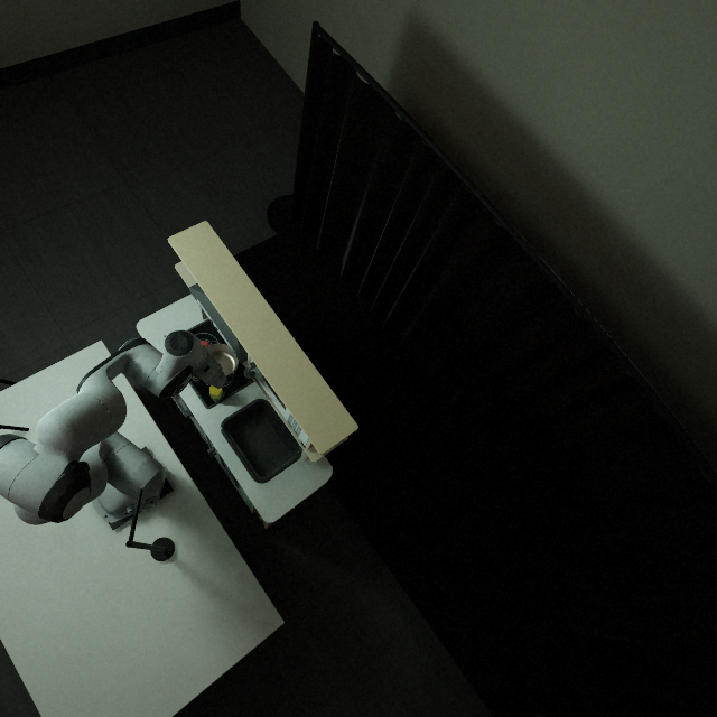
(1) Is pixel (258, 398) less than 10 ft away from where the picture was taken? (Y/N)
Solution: Y
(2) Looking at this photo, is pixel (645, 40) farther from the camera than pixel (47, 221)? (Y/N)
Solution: N
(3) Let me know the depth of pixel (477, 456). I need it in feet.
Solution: Approximately 7.7 ft
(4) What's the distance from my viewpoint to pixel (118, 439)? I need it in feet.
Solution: Approximately 4.3 ft
